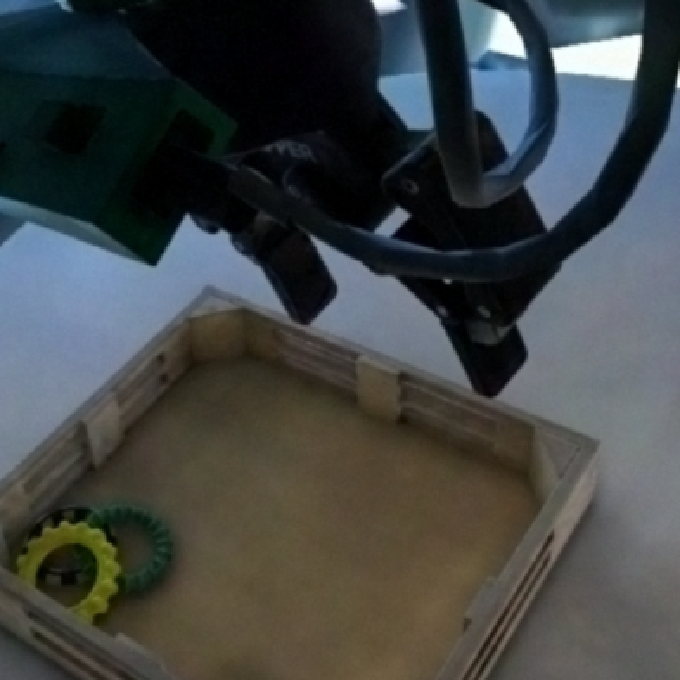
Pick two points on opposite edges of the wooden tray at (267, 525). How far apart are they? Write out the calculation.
Physical size ~ 30.5 cm
Endpoints: (74, 411), (496, 660)
Size in the image = sqrt((496 - 74)**2 + (660 - 411)**2) = 490 px
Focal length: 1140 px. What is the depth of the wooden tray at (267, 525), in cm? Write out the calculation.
Depth = focal length * physical size / size in the image = 1140 * 30.5 / 490 = 71.0 cm
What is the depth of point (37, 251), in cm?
100.1
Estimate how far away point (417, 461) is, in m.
0.76
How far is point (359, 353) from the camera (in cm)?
78.0
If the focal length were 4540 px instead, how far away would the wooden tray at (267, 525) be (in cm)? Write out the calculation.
Depth = focal length * physical size / size in the image = 4540 * 30.5 / 490 = 282.6 cm
